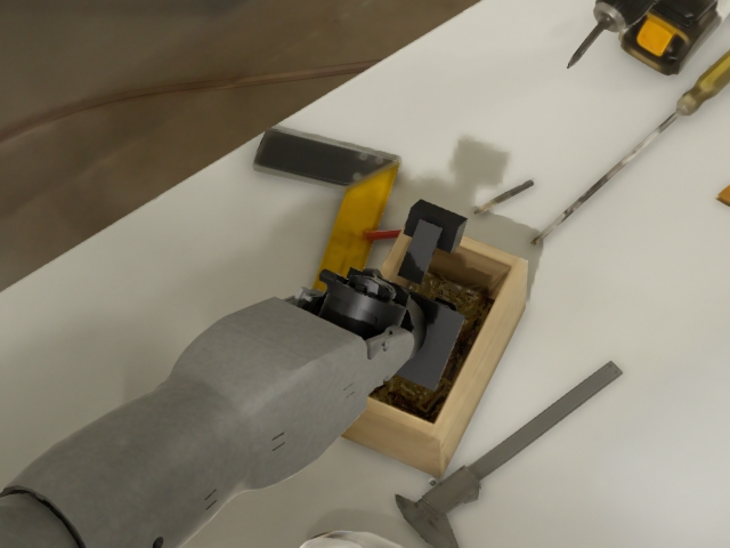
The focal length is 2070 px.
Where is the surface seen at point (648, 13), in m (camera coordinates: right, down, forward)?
(0.265, -0.244, 1.932)

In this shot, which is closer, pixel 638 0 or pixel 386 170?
pixel 638 0

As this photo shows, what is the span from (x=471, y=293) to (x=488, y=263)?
6.6cm

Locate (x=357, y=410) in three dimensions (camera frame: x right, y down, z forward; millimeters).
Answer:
(-5, 98, 1493)

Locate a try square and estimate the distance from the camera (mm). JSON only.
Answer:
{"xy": [281, 150], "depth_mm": 1910}

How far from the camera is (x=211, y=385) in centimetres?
140.9

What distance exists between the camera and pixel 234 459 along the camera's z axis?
4.562 feet

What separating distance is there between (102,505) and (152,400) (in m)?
0.10

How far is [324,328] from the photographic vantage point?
147.4 cm

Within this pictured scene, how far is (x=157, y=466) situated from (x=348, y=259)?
55.3 cm

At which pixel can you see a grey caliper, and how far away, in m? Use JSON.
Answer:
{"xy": [427, 509], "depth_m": 1.753}

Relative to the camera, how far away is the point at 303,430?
1445mm

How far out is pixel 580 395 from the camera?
1.79 metres

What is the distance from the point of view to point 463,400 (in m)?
1.72

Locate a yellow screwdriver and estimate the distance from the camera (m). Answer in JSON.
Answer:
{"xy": [703, 85], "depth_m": 1.912}

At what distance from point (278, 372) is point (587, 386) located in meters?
0.46

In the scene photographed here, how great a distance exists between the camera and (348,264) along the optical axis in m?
1.86

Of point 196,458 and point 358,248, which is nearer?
point 196,458

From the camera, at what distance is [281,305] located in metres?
1.50

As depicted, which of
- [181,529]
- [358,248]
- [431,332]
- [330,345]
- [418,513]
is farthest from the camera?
[358,248]
